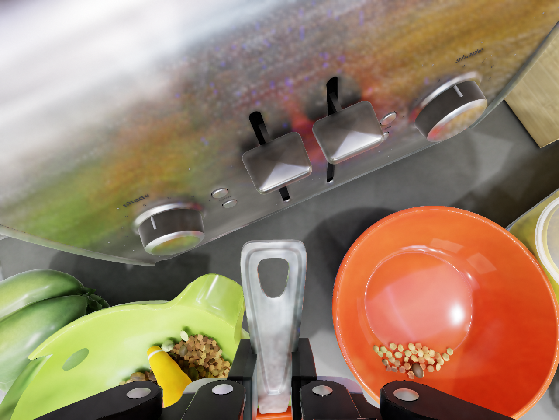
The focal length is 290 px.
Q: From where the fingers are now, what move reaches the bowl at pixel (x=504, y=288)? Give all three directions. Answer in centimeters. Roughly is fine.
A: right: 16, up: 1, forward: 9
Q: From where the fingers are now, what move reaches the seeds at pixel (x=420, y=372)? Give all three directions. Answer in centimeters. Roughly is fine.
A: right: 10, down: 5, forward: 10
